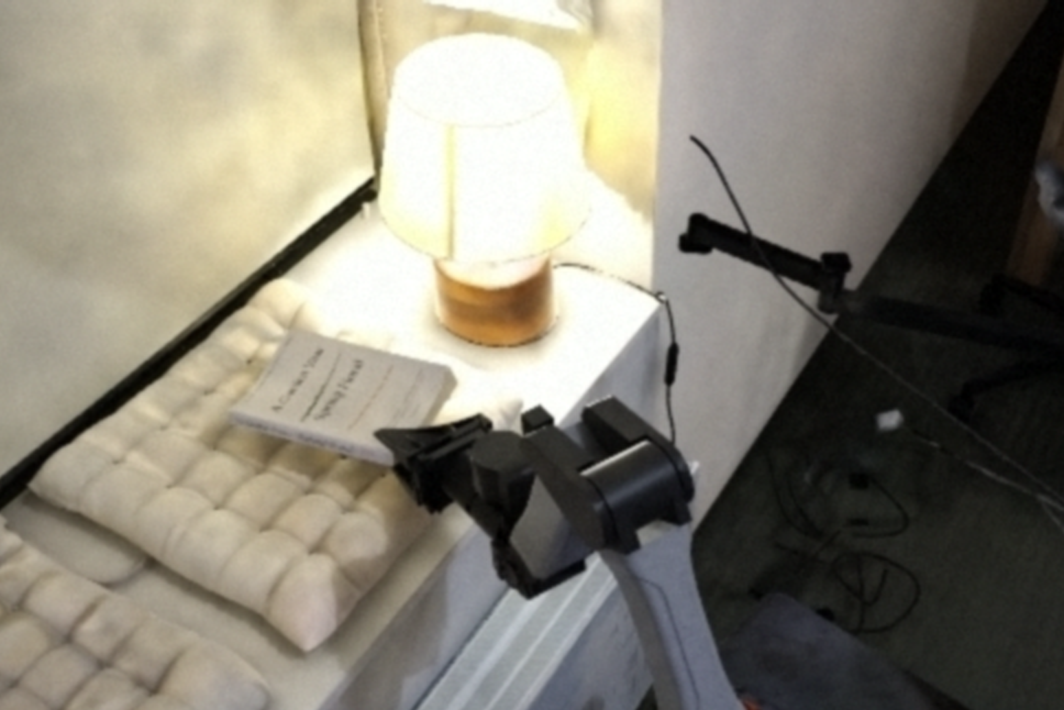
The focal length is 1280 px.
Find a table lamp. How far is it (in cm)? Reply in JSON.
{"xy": [462, 183], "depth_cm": 145.7}
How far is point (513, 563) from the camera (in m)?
1.241
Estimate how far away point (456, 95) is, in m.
1.621
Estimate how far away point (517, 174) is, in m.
1.458
